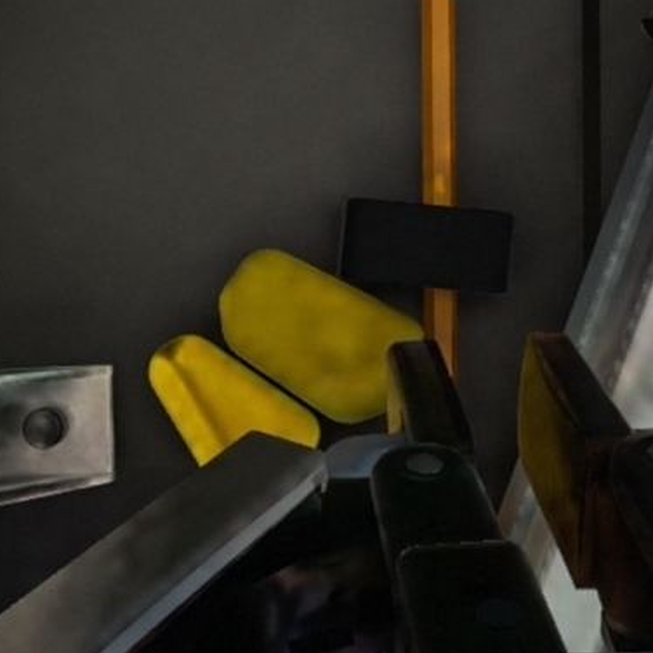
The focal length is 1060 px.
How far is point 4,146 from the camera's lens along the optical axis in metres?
0.24

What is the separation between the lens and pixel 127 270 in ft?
0.79

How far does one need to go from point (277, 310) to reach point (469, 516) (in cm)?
11.8

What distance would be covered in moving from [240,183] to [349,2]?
0.158 ft

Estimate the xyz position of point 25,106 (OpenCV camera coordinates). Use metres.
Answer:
(-0.068, -0.050, 0.237)

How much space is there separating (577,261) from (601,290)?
3.0 cm

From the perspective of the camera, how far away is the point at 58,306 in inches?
9.44

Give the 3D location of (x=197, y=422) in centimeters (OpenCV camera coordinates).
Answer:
(-2.8, 2.1, 23.3)

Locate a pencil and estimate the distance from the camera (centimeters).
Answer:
(438, 46), 23.4 centimeters

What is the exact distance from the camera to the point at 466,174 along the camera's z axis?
24.3cm

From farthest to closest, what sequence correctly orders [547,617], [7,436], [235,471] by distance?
1. [7,436]
2. [235,471]
3. [547,617]

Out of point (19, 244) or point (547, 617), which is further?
point (19, 244)

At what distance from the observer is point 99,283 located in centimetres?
24.0

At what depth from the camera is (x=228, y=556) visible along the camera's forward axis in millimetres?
104

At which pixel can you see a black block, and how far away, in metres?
(424, 259), 0.228 metres

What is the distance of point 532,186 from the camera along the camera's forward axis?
0.24m

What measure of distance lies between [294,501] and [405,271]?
0.395 ft

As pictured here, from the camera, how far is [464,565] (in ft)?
0.32

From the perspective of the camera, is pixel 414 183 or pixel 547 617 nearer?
pixel 547 617
